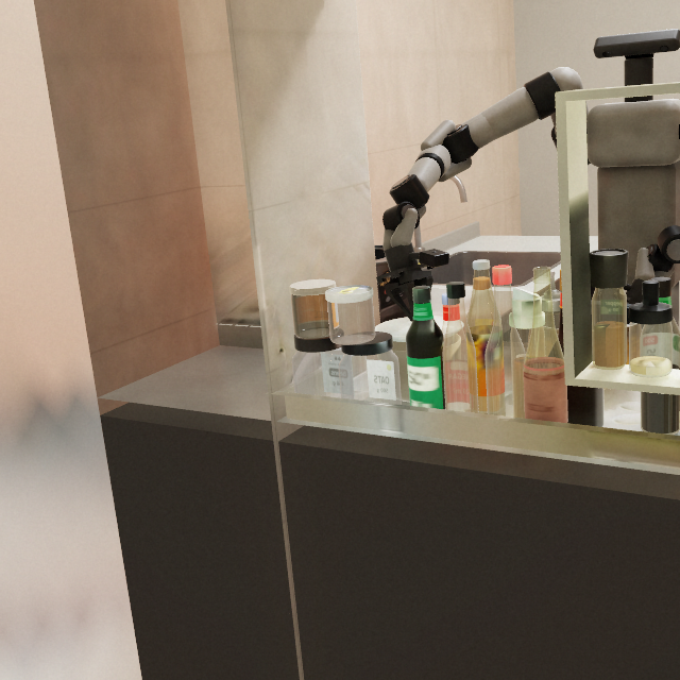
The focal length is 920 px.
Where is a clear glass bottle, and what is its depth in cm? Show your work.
Pixel: (548, 383)
Opposite edges: (541, 266), (546, 420)
Size in the image = √((546 − 541)² + (420 − 266)²) = 154 px
Actual size ≈ 24.6 cm
Distance from the camera = focal length × actual size / size in the image = 920 × 24.6 / 154 = 147.0 cm
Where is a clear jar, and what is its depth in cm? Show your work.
Pixel: (351, 305)
Opposite edges: (348, 285), (352, 345)
Size in the image = √((352 − 348)² + (345 − 285)²) = 60 px
Actual size ≈ 11.3 cm
Distance from the camera = focal length × actual size / size in the image = 920 × 11.3 / 60 = 173.3 cm
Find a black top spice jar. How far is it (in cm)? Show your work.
Pixel: (659, 356)
Opposite edges: (650, 280), (650, 377)
Size in the image = 377 − 280 = 97 px
Actual size ≈ 14.4 cm
Distance from the camera = focal length × actual size / size in the image = 920 × 14.4 / 97 = 136.6 cm
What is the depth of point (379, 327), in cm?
178.8
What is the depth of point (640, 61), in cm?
195.2
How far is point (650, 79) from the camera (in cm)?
196.7
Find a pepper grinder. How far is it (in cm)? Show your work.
Pixel: (607, 339)
Opposite edges: (608, 248), (608, 369)
Size in the image = 369 − 248 = 121 px
Actual size ≈ 18.5 cm
Distance from the camera = focal length × actual size / size in the image = 920 × 18.5 / 121 = 140.7 cm
